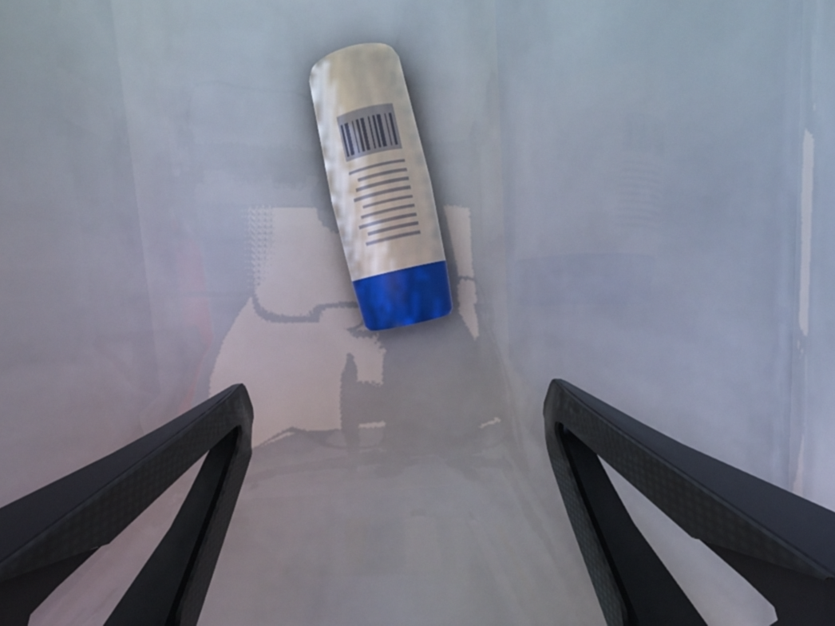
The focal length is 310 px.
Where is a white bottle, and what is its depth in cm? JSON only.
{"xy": [369, 136], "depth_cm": 16.4}
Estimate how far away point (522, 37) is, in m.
0.163
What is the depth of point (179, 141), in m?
0.184
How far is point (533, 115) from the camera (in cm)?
16.2
